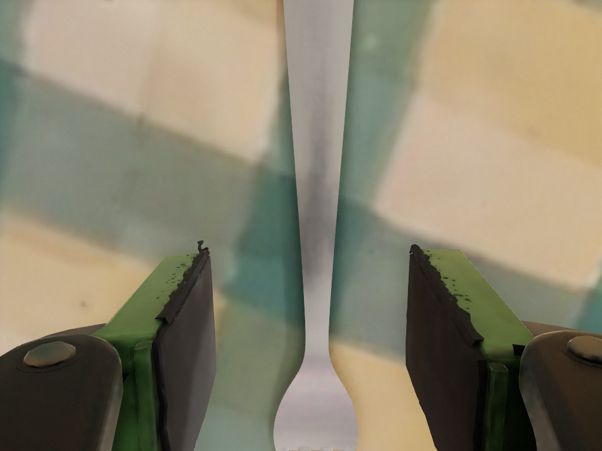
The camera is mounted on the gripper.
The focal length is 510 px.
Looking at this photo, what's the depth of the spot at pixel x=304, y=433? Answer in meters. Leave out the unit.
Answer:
0.134
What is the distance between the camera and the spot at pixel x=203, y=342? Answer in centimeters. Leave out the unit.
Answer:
8.2
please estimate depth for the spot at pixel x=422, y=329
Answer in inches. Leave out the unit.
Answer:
3.2
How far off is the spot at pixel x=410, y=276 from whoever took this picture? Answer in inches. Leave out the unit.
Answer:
3.5
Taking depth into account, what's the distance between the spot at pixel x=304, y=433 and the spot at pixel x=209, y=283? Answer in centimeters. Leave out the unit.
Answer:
6.5
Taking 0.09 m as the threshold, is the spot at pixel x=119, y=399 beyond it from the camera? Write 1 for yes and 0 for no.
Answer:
0
